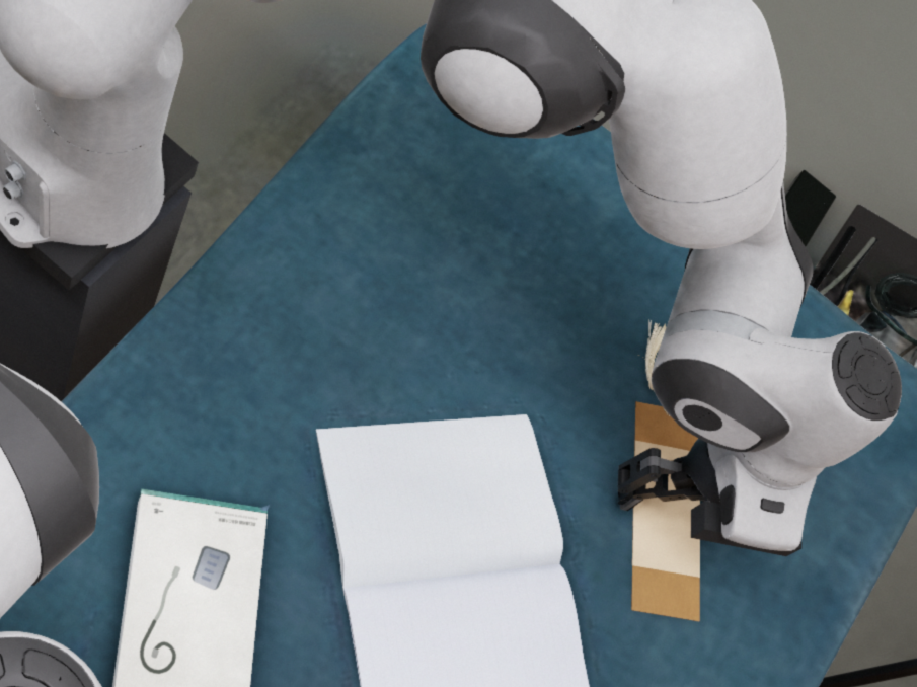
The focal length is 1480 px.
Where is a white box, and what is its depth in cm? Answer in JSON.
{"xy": [194, 587], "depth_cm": 122.5}
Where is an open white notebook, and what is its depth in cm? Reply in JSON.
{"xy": [429, 645], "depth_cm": 128.1}
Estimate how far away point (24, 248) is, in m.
1.31
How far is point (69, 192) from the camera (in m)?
1.24
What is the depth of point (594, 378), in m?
1.44
